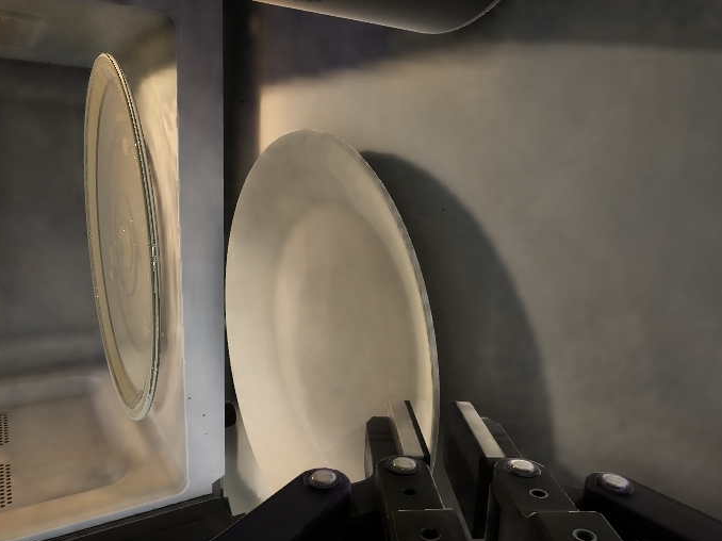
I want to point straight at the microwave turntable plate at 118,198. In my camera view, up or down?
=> up
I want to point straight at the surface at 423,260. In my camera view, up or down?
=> up
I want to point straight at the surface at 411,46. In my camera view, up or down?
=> up
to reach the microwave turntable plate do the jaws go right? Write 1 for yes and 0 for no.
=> 0
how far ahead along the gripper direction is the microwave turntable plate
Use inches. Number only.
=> 10.9
